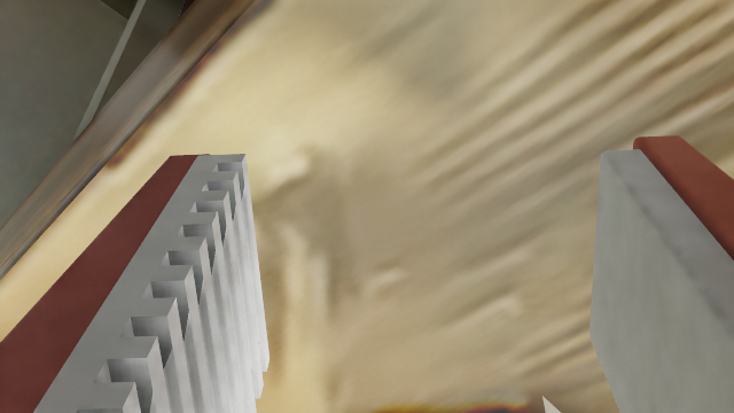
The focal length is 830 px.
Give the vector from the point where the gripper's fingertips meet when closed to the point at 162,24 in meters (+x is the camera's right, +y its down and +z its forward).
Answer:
(-0.195, -0.173, 0.695)

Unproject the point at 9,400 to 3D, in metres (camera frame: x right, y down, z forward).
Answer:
(-0.017, 0.009, 0.038)

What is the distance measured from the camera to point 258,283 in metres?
0.072

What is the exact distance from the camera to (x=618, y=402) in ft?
0.212

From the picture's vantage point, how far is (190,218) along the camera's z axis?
2.21 inches

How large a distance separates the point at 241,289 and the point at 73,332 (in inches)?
0.90

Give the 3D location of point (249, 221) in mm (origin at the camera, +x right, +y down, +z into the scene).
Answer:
(-10, 1, 68)

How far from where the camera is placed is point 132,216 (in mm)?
58

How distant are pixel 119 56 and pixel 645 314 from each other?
0.692 m

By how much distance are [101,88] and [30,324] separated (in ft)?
2.198

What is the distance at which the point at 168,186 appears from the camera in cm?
6.3

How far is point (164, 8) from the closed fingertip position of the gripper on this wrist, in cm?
76.5

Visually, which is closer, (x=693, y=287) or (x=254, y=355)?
(x=693, y=287)

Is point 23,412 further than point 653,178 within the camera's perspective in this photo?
No

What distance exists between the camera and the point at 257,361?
0.070 m

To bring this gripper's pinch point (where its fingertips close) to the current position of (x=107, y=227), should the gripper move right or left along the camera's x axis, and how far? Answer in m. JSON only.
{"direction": "left", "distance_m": 0.023}

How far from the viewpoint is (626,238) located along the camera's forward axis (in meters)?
0.060

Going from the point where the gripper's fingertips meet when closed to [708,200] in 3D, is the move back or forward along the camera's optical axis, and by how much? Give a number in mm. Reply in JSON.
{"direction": "back", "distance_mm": 17}

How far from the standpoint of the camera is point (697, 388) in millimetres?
47

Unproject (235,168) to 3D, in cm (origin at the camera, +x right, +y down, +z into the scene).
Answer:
(-1.1, -0.3, 6.6)

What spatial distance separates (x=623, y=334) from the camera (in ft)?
0.205

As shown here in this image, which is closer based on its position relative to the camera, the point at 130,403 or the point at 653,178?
the point at 130,403
